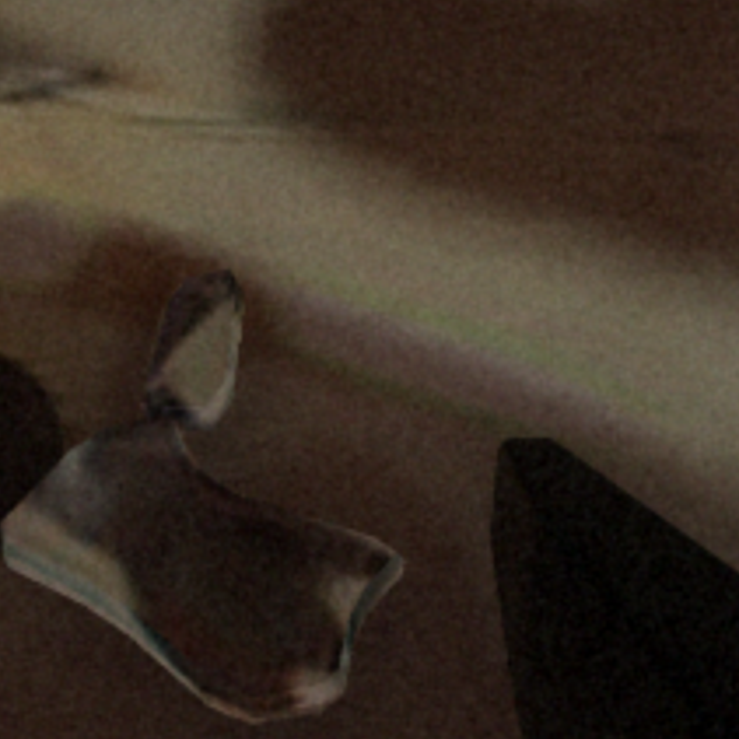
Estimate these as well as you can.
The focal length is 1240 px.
How far is it from the spot at [418, 404] over to the spot at [239, 660]? Measure in m. Roughly is fine. Digits only. 0.03
How far is it from the spot at [411, 260] over to the spot at [229, 103]? Measure in m. Roughly is fine. Digits only. 0.03
Guess how far the spot at [229, 103] is from the lens. Measure in m. Roughly is fine. Digits only. 0.14
Please determine whether the spot at [239, 660] is closer to the camera than the spot at [411, 260]. yep
What's the range from the camera to the spot at [418, 404]? Measure in m. Roughly is fine. Digits only. 0.12
Is the spot at [194, 383] less than 0.27 meters away from where the picture was taken? yep
What distance is the spot at [124, 373] from the camera at? Measure in m. Roughly is fine. Digits only. 0.12
what depth is the spot at [155, 309] at
Measure in m. Roughly is fine. Digits only. 0.12
